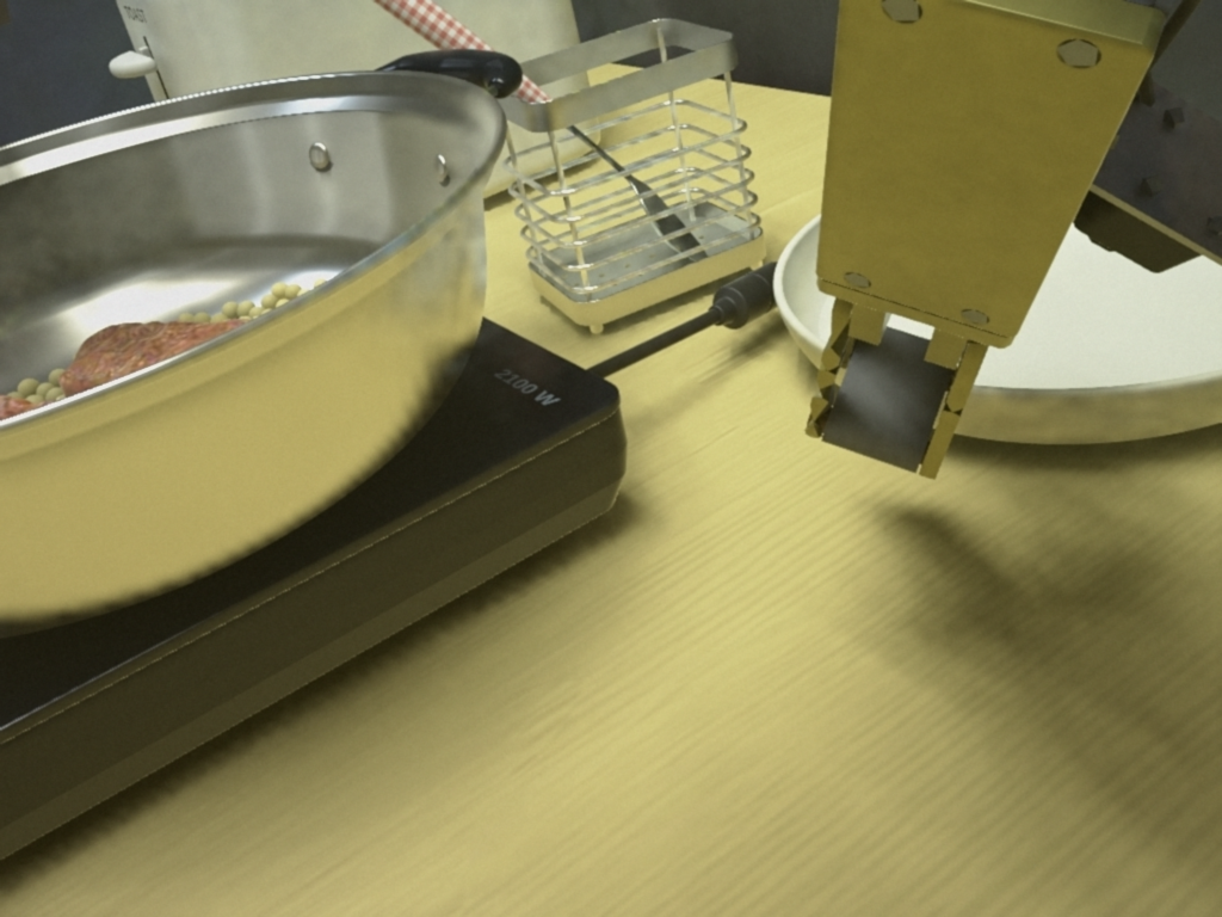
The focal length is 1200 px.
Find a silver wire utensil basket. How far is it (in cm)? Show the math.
Location: (580, 259)
Endpoints: (601, 37), (669, 298)
Apparent span = √((669 − 601)² + (298 − 37)²) = 270 px
Physical span ≈ 12.3 cm
Distance = focal length × physical span ÷ apparent span = 1200 × 12.3 ÷ 270 = 54.7 cm
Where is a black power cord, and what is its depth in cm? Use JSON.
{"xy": [736, 302], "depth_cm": 46.2}
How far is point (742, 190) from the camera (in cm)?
52.4
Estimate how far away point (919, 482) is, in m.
0.385
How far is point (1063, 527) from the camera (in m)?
0.352
